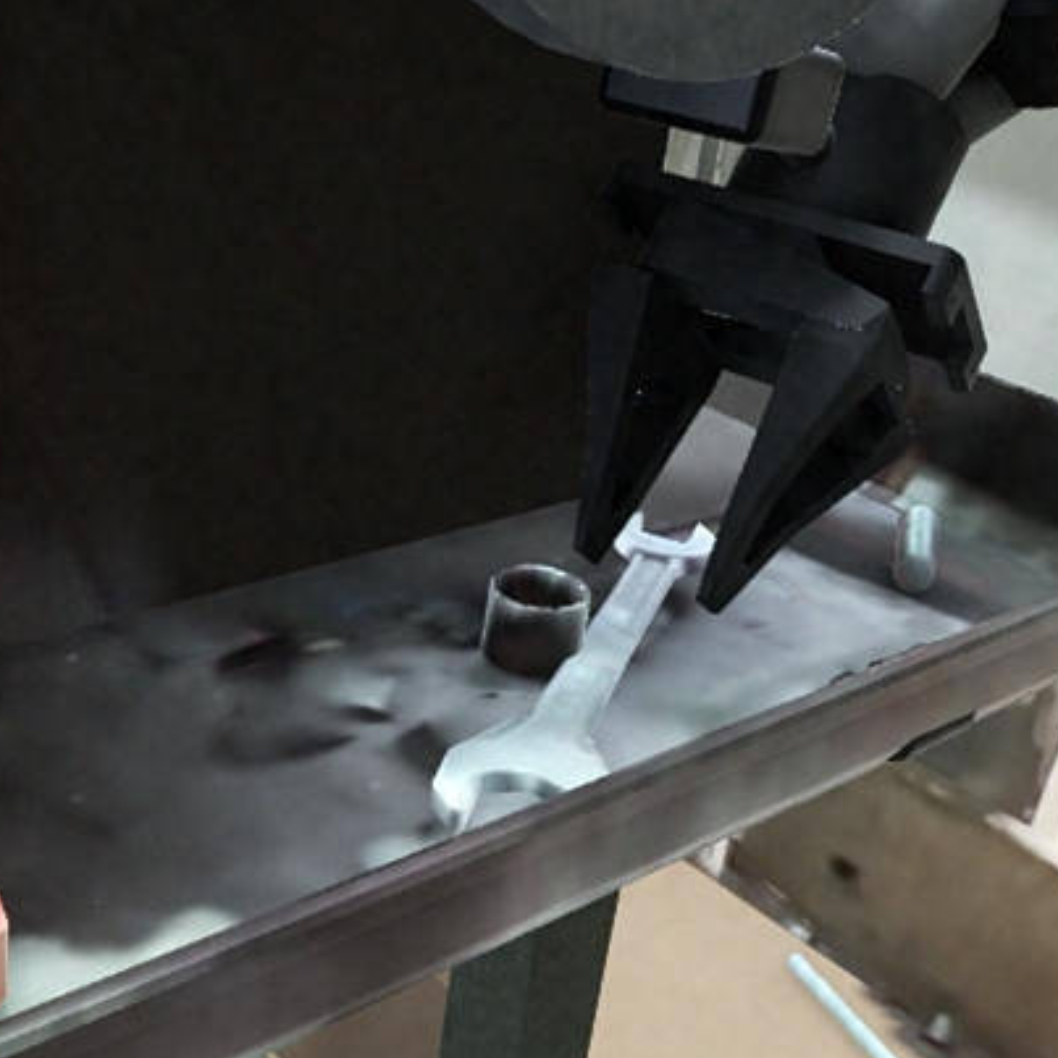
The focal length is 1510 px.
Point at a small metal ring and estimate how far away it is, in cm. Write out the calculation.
Position in the image: (529, 626)
Edge pixels: (485, 614), (585, 629)
Size in pixels = sqrt((585 - 485)**2 + (629 - 614)**2) = 101 px
Physical size ~ 2.6 cm
Distance = focal length * physical size / size in pixels = 1510 * 2.6 / 101 = 38.9 cm
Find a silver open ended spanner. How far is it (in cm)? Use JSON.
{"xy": [536, 760], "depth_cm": 35.0}
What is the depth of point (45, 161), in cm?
32.8
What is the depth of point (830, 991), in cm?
118.5
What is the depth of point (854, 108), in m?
0.395
